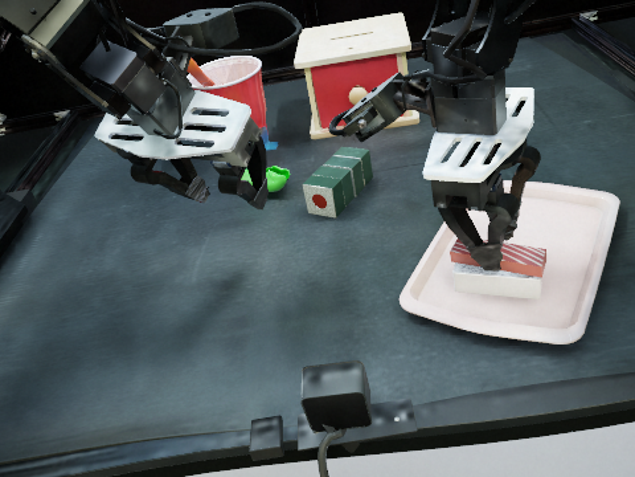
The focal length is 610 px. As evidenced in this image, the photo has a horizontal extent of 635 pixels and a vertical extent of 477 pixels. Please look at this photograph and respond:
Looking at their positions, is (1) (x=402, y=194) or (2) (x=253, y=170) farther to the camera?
(1) (x=402, y=194)

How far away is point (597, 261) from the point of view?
50.6cm

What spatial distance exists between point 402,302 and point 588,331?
0.147 meters

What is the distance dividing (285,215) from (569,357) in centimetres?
35.0

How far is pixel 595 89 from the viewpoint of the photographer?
0.805 m

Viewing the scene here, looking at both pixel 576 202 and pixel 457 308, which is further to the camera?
pixel 576 202

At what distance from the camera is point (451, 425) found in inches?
16.58

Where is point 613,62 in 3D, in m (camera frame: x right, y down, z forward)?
(0.429, -0.254, 0.868)

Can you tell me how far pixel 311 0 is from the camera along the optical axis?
97.6cm

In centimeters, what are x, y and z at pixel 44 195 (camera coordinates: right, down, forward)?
(-37.6, -5.9, 85.5)

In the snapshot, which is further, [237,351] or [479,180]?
[237,351]

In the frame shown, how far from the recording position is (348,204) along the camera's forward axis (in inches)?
26.88

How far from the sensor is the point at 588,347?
1.479 ft

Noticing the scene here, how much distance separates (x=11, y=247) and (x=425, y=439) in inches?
22.10

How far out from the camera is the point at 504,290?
50.4 cm

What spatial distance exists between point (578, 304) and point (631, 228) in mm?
128

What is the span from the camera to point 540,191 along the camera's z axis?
613 mm
